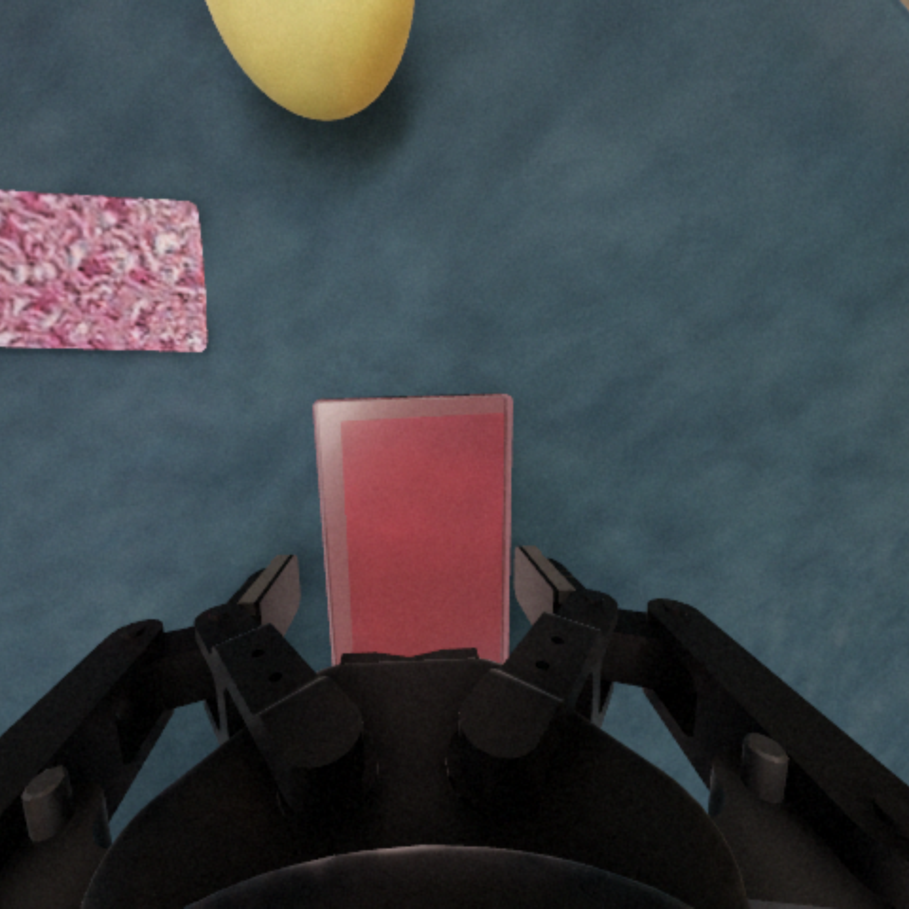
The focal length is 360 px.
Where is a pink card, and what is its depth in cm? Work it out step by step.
Location: (91, 292)
Edge pixels: (74, 348), (78, 195)
Size in pixels = √((78 − 74)² + (348 − 195)²) = 153 px
Real size ≈ 5.5 cm
Depth = focal length × real size ÷ size in pixels = 360 × 5.5 ÷ 153 = 12.9 cm
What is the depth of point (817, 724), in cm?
6.0
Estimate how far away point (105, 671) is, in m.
0.08
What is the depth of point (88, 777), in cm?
6.6
